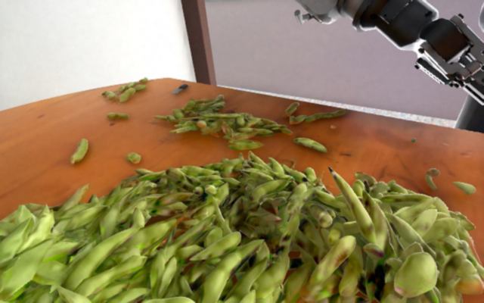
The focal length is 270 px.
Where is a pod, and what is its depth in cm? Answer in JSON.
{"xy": [422, 270], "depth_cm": 15.6}
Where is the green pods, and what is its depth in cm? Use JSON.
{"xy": [243, 134], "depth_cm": 34.4}
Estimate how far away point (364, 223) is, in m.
0.18
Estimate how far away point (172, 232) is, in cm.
21.4
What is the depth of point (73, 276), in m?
0.17
